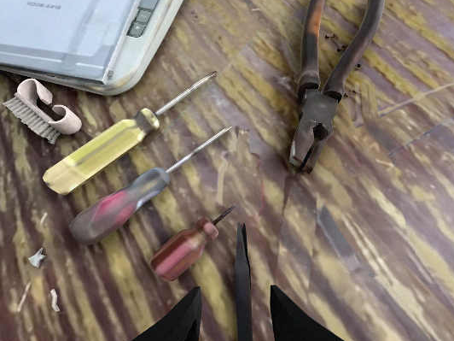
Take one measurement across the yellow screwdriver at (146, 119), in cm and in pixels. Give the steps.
Real span ≈ 16.3 cm
Edge pixels: (50, 187), (216, 71)
Span in the image = √((216 − 50)² + (187 − 71)²) = 203 px
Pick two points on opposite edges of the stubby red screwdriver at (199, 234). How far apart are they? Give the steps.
Real span ≈ 6.9 cm
Edge pixels: (155, 273), (235, 205)
Span in the image = √((235 − 155)² + (273 − 205)²) = 105 px
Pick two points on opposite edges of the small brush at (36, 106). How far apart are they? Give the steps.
Real span ≈ 5.6 cm
Edge pixels: (17, 89), (66, 134)
Span in the image = √((66 − 17)² + (134 − 89)²) = 67 px
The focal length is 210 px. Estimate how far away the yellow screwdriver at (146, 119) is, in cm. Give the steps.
Depth = focal length × real span ÷ span in the image = 210 × 16.3 ÷ 203 = 16.9 cm
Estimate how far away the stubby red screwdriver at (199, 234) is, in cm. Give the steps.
Depth = focal length × real span ÷ span in the image = 210 × 6.9 ÷ 105 = 13.8 cm
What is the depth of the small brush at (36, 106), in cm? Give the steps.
Depth = focal length × real span ÷ span in the image = 210 × 5.6 ÷ 67 = 17.6 cm
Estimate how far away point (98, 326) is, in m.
0.142
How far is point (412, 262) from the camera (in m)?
0.147
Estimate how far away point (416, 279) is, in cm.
14.4
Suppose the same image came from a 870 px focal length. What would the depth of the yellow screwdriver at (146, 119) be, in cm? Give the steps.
Depth = focal length × real span ÷ span in the image = 870 × 16.3 ÷ 203 = 69.9 cm
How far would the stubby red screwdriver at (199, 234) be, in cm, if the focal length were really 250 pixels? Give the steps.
Depth = focal length × real span ÷ span in the image = 250 × 6.9 ÷ 105 = 16.4 cm
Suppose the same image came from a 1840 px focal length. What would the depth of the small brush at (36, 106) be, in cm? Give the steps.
Depth = focal length × real span ÷ span in the image = 1840 × 5.6 ÷ 67 = 153.8 cm
